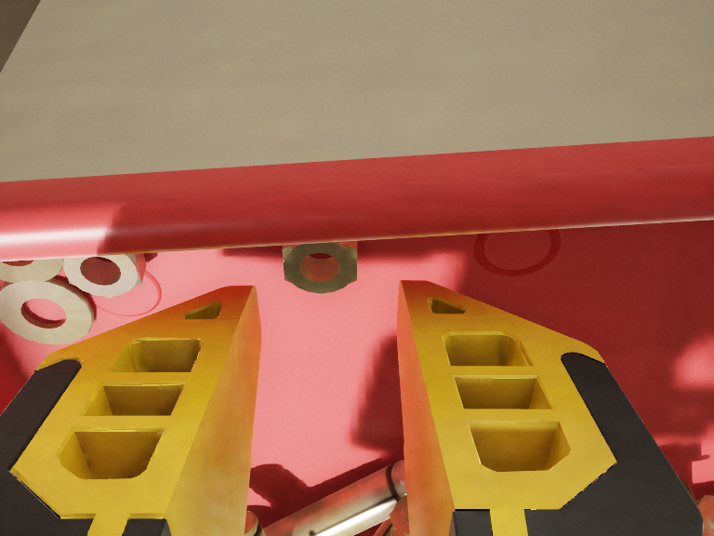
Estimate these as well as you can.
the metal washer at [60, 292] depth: 16.6 cm.
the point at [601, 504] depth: 8.9 cm.
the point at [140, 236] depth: 11.2 cm.
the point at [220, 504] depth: 11.9 cm.
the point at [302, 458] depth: 20.9 cm.
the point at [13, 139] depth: 17.3 cm.
